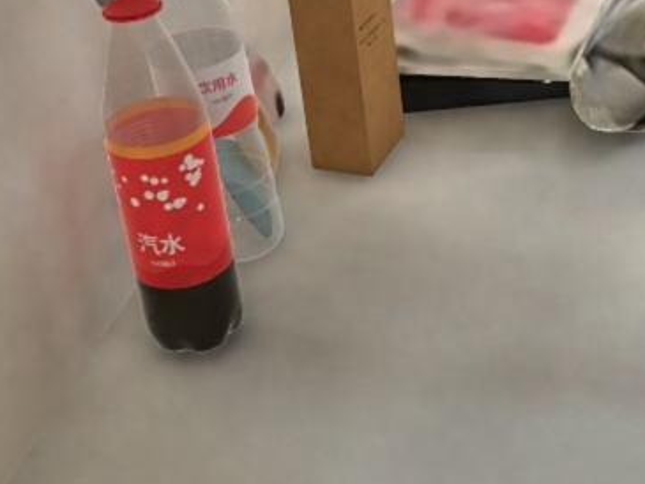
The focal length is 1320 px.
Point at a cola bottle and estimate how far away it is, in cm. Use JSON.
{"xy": [166, 113], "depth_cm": 69.0}
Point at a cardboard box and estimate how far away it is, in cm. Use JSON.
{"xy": [347, 27], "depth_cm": 86.7}
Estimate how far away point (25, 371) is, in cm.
70.4
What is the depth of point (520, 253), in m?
0.811
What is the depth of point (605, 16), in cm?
98.3
